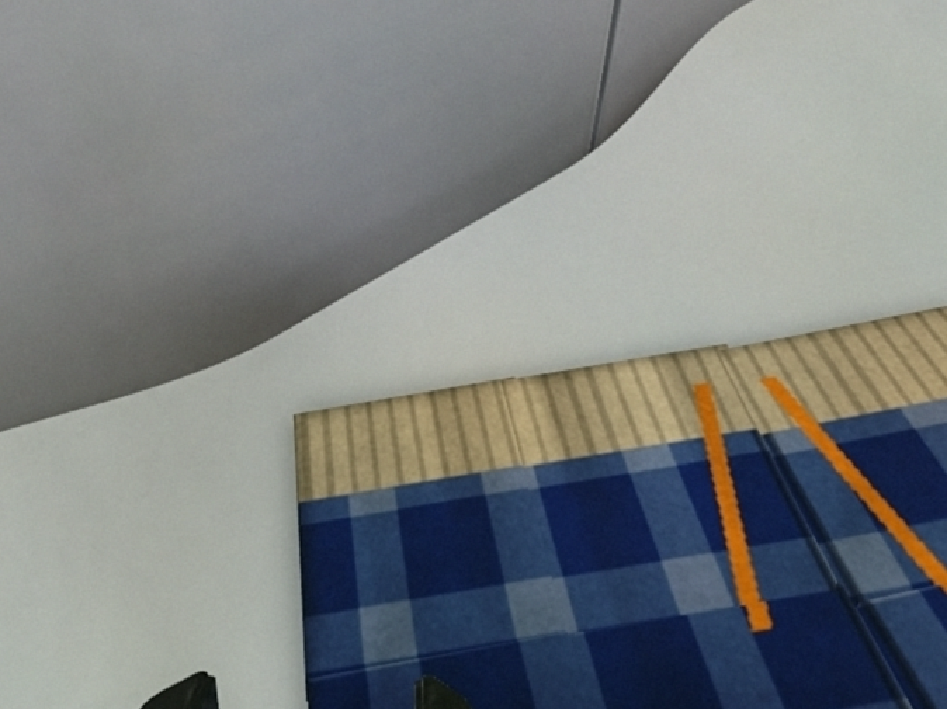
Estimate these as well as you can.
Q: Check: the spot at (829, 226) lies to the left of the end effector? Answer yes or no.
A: no
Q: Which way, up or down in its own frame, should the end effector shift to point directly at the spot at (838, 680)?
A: down
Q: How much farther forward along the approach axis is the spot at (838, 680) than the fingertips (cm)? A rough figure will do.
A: 3 centimeters
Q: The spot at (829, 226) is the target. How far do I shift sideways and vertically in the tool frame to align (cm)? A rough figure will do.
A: 17 centimeters right / 7 centimeters up
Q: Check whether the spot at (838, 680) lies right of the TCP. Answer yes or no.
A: yes
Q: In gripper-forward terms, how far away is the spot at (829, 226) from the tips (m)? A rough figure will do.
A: 0.15 meters
